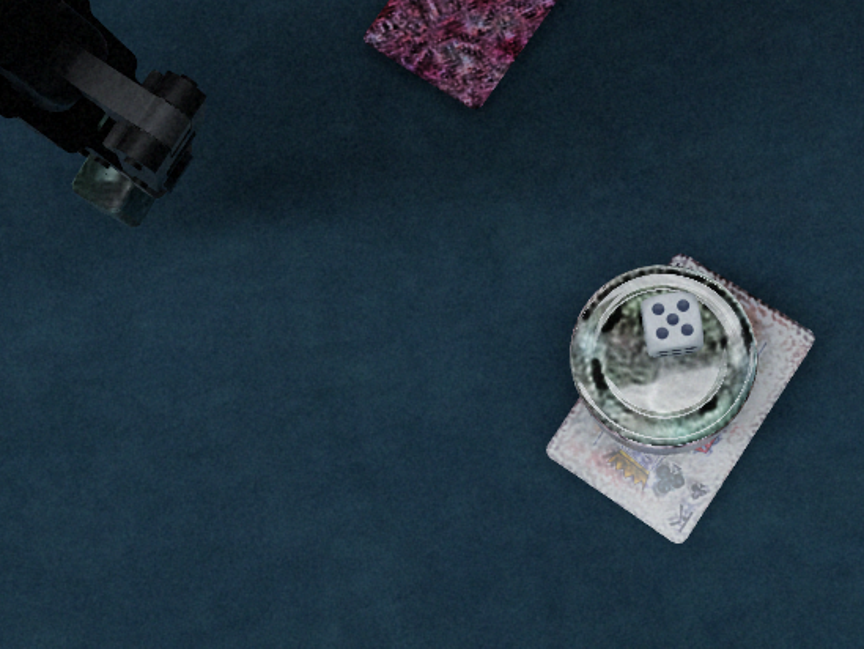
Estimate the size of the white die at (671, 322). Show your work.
Physical size ≈ 2.0 cm
Endpoints: (667, 293), (677, 355)
Apparent size = √((677 - 667)² + (355 - 293)²) = 63 px
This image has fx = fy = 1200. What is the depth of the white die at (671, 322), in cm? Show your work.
Depth = focal length × physical size / apparent size = 1200 × 2.0 / 63 = 38.1 cm
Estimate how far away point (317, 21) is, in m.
0.472
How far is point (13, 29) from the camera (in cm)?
27.7
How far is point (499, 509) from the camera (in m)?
0.415
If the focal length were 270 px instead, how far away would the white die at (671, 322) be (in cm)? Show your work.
Depth = focal length × physical size / apparent size = 270 × 2.0 / 63 = 8.6 cm
